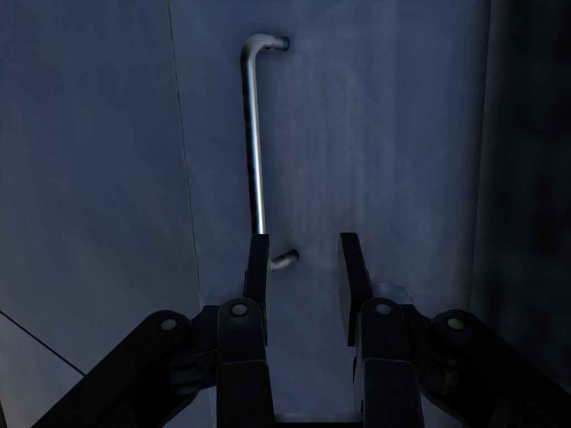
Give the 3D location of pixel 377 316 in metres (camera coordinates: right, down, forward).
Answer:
(0.025, 0.028, 0.120)

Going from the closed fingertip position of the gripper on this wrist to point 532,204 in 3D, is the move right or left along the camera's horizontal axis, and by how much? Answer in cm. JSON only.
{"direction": "right", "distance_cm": 7.3}

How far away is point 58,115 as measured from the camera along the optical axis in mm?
359

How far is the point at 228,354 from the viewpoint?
10.9 cm

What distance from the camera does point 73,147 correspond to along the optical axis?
0.355 m

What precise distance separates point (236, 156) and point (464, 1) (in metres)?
0.131

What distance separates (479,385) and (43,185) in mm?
411

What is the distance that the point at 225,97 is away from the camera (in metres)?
0.233

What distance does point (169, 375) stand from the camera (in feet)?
0.387

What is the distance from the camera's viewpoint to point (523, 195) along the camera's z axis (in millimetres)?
144

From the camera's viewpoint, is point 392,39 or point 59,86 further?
point 59,86

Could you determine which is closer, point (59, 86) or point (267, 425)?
point (267, 425)

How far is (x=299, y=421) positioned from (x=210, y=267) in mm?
186

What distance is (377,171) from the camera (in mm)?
185

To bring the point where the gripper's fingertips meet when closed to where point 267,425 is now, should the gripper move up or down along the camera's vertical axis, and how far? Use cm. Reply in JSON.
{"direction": "down", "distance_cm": 2.7}

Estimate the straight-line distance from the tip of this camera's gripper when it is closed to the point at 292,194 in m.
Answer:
0.057

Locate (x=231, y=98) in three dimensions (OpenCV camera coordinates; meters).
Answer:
(-0.028, -0.060, 0.230)

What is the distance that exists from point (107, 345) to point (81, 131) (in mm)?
194

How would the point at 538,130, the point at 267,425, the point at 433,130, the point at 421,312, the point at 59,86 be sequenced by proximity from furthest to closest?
the point at 59,86 → the point at 421,312 → the point at 433,130 → the point at 538,130 → the point at 267,425

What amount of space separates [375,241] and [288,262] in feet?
0.155

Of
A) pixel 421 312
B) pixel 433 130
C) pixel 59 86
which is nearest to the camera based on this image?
pixel 433 130

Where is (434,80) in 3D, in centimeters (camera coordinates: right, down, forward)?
(5.4, -4.9, 16.2)

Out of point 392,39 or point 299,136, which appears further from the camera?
point 299,136

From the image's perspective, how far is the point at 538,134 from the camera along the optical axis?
137mm

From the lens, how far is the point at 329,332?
0.224 meters

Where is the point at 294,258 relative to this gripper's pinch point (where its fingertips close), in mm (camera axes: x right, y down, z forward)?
(-3, 7, 54)

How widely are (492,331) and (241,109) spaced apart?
0.524 feet
